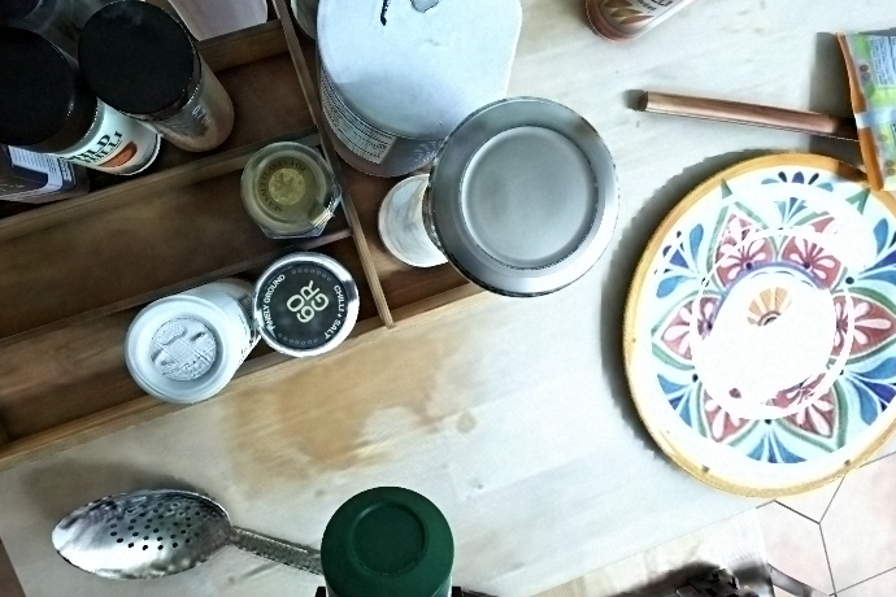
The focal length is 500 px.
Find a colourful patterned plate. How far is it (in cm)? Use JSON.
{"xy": [757, 362], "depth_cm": 39.2}
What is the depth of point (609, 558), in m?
0.394
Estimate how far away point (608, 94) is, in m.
0.366
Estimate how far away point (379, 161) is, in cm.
27.8
